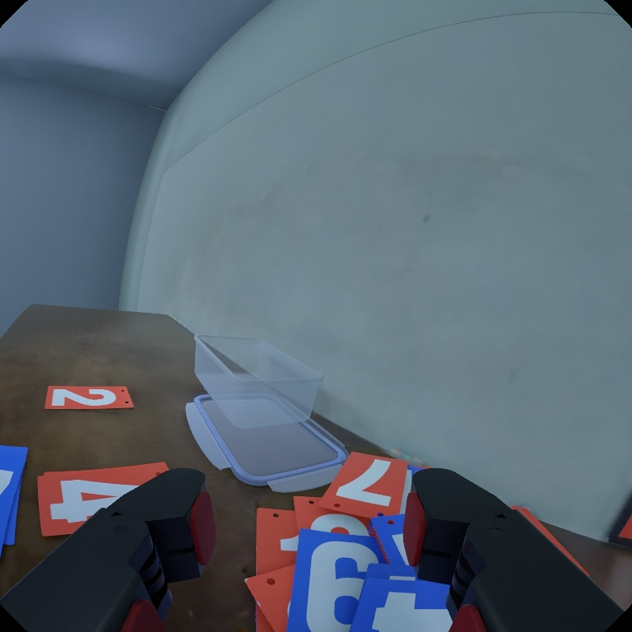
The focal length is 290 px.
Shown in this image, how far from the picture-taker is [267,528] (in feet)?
0.704

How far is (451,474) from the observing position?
124 millimetres

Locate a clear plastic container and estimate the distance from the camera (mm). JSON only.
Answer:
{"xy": [256, 394], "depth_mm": 370}

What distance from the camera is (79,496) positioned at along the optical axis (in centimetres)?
16.7

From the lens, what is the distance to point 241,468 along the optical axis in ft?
0.956

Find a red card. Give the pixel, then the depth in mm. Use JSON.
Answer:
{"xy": [369, 482], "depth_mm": 290}

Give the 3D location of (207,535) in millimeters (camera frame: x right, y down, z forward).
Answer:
(-51, 103, 105)

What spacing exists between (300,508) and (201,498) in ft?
0.598

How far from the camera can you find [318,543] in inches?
7.72

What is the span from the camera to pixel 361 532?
22.3 cm

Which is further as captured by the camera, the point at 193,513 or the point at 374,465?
the point at 374,465

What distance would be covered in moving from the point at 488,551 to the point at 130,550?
115 mm

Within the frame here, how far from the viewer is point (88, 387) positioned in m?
0.368

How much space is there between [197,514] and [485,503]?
121mm

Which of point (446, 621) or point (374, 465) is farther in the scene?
point (374, 465)

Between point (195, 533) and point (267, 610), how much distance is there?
4.40 inches

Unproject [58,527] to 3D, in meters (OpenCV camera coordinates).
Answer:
(-0.203, 0.167, 0.124)

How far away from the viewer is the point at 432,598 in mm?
121

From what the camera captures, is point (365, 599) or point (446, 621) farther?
point (365, 599)
